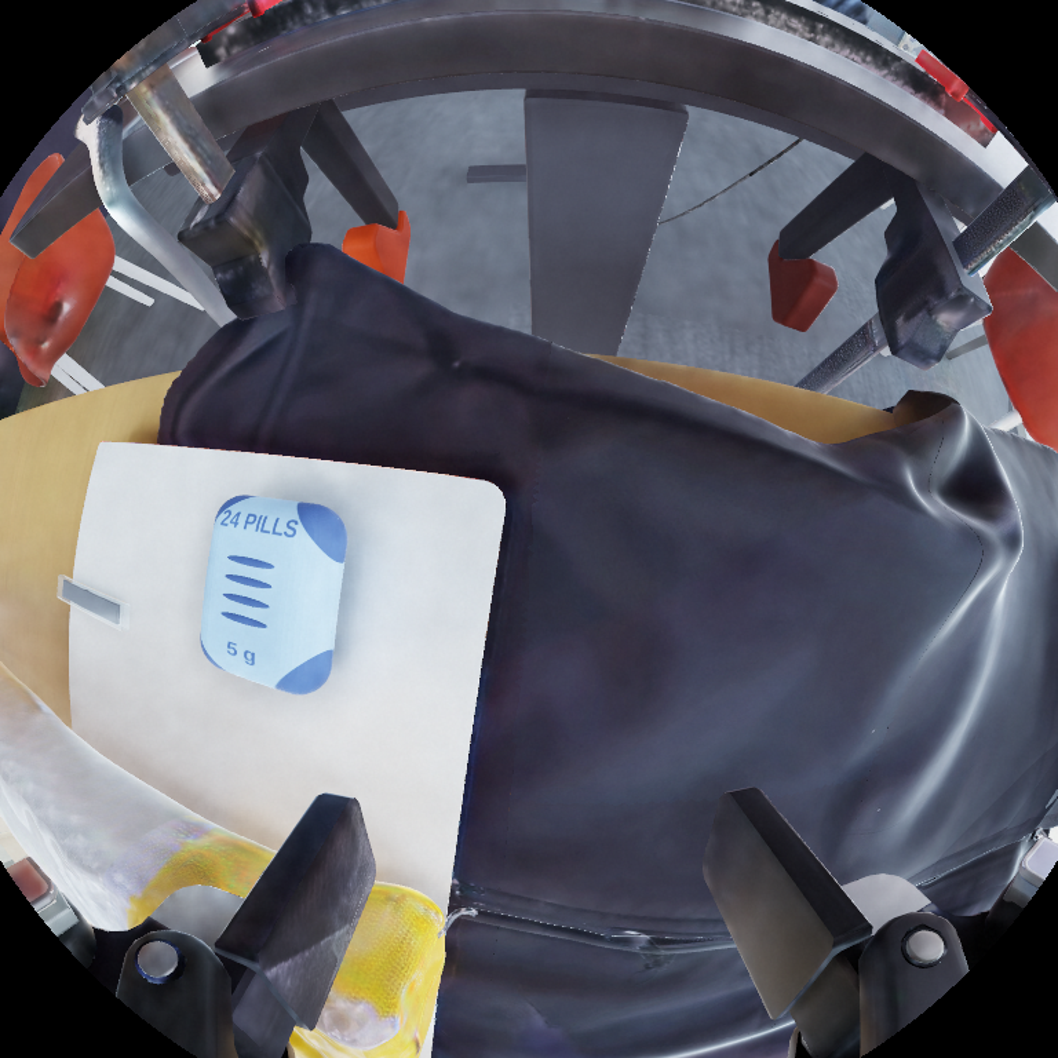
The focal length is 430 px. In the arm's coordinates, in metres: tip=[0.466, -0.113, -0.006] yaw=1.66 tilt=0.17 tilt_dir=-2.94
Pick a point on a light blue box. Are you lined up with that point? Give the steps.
Light blue box: at (281, 565)
Spot straight below the gripper: (540, 748)
Error right in the picture: about -0.063 m
Error up in the picture: about 0.049 m
Picture right, in the arm's axes = (cos(yaw), sin(yaw)) = (cos(1.66), sin(1.66)) = (-0.089, 0.996)
Picture up, in the arm's axes = (-sin(yaw), cos(yaw)) = (-0.996, -0.089)
Move = error right * picture right + error up * picture up = -0.063 * (-0.089, 0.996) + 0.049 * (-0.996, -0.089) = (-0.043, -0.067) m
Target = tip + move = (0.466, -0.113) + (-0.043, -0.067) = (0.423, -0.180) m
Length of the move = sqrt((-0.043)^2 + (-0.067)^2) = 0.080 m
Lined up (within 0.02 m)? 0.080 >= 0.02, so no
